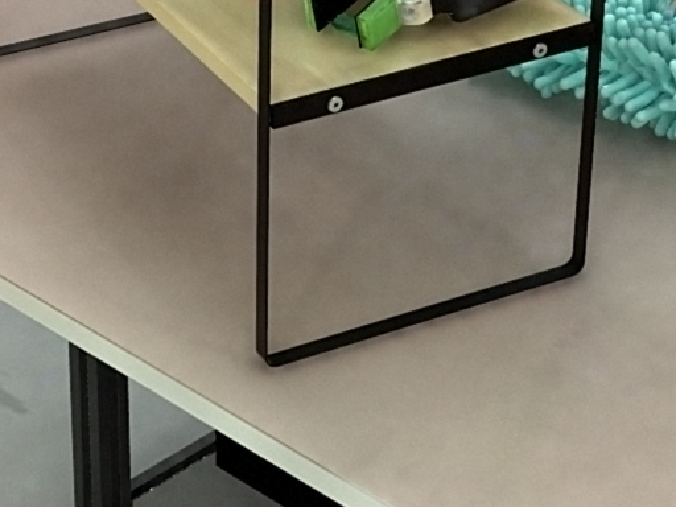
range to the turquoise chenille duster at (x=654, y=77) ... 5ft
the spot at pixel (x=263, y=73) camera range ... 4ft
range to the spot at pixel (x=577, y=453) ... 4ft
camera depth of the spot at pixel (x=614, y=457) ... 4ft
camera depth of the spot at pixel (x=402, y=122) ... 5ft
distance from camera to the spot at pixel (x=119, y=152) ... 5ft
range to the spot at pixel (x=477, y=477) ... 4ft
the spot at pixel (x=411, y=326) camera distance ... 5ft
